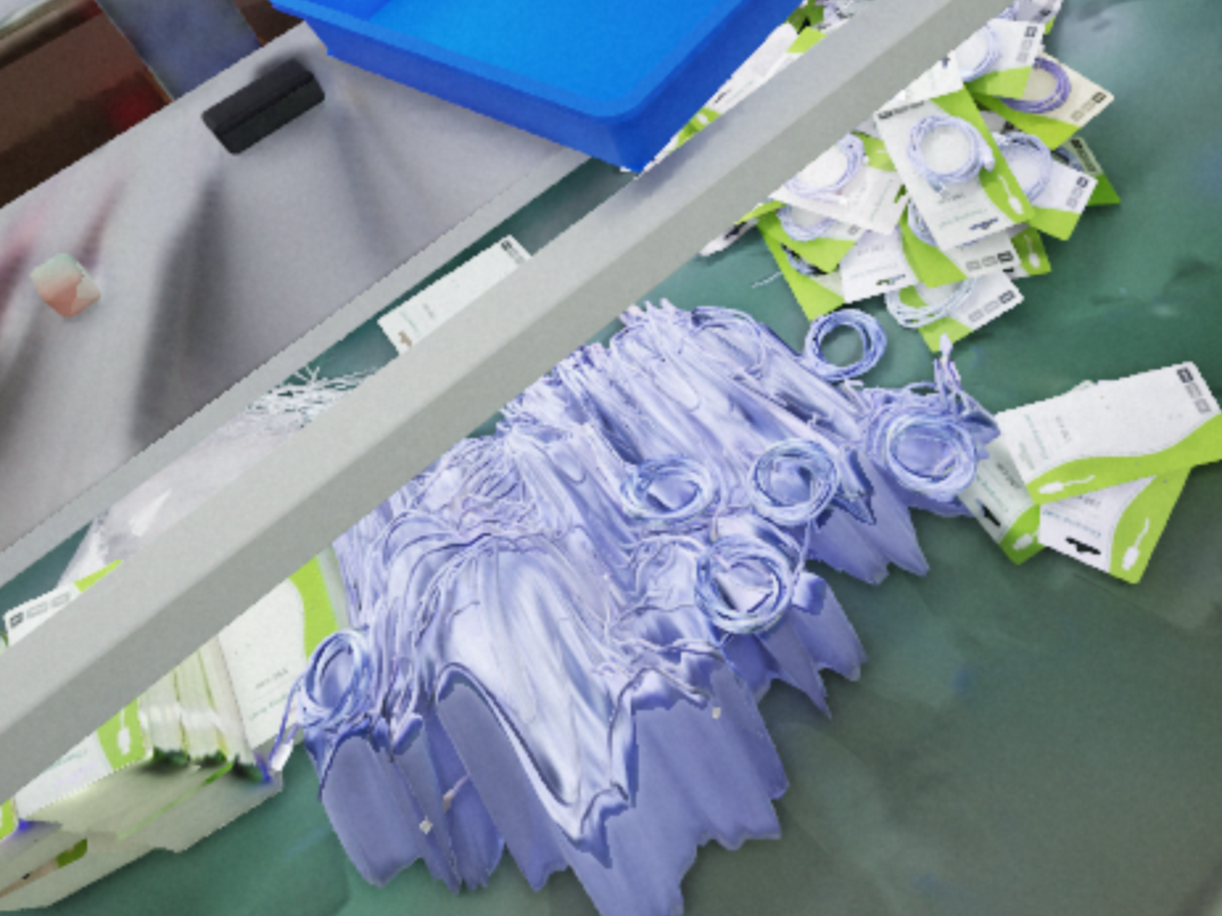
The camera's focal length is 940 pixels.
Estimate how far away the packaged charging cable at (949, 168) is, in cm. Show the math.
Actual size ≈ 10.4 cm
Edge pixels: (908, 190), (997, 143)
Size in the image = √((997 - 908)² + (190 - 143)²) = 101 px
Distance from the camera = focal length × actual size / size in the image = 940 × 10.4 / 101 = 96.8 cm
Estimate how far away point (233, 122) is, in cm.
56.5
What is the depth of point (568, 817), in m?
0.674
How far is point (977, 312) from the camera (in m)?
0.923
